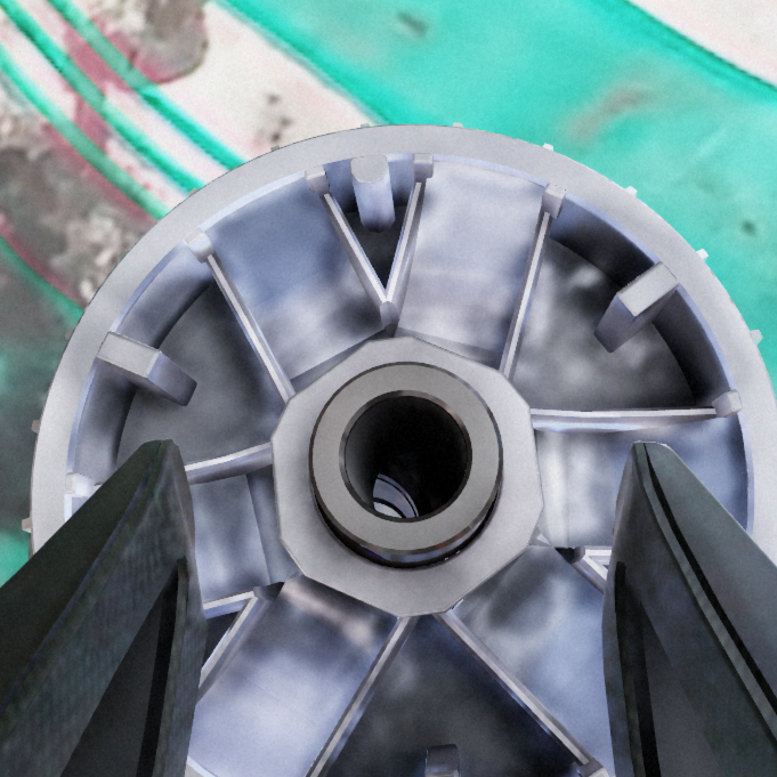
Operator question: is point (490, 227) on the right of the gripper?
yes
Give me the range from the camera to the dark grey metal sleeve. Tell me briefly.
Looks like 12.1 cm.
left or right for point (534, 155)
Tell me briefly.
Going by the photo, right.
How far does point (326, 443) sit from the gripper fingertips? Tell me briefly.
Looks like 1.8 cm.
What's the depth to point (534, 155)? Tell me briefly.
Approximately 14.1 cm.
